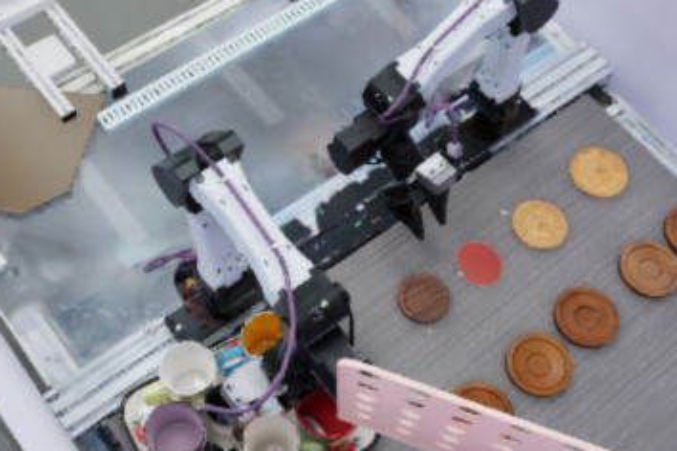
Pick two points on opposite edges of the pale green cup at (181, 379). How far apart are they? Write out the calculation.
True span ≈ 8.1 cm
Opposite edges: (158, 365), (206, 394)
Span in pixels = √((206 - 158)² + (394 - 365)²) = 56 px
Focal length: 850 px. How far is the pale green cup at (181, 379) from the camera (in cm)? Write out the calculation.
Depth = focal length × true span / span in pixels = 850 × 8.1 / 56 = 122.9 cm
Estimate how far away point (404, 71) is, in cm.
121.7
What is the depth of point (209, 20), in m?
1.719
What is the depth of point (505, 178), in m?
1.576
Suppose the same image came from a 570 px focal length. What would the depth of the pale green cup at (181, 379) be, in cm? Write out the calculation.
Depth = focal length × true span / span in pixels = 570 × 8.1 / 56 = 82.4 cm
